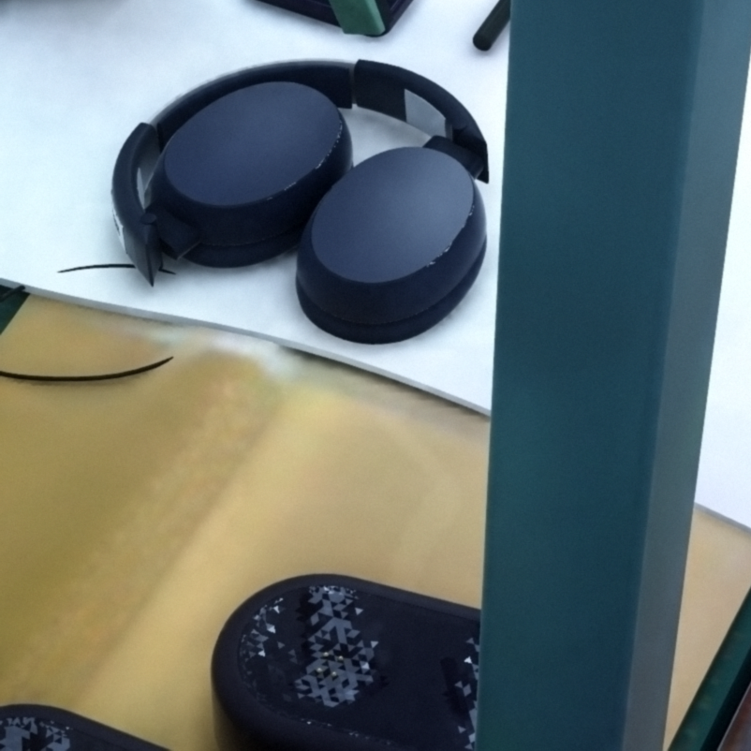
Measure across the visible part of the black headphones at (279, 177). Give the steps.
Physical span ≈ 17.6 cm
Opposite edges: (129, 135), (486, 235)
Span in the image = √((486 - 129)² + (235 - 135)²) = 371 px
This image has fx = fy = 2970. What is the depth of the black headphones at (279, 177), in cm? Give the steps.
Distance from the camera = focal length · physical span / span in the image = 2970 · 17.6 / 371 = 140.9 cm
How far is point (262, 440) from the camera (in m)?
1.276
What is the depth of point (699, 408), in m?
0.673
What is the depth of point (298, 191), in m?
1.332
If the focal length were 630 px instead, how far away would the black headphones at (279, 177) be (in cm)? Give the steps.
Distance from the camera = focal length · physical span / span in the image = 630 · 17.6 / 371 = 29.9 cm
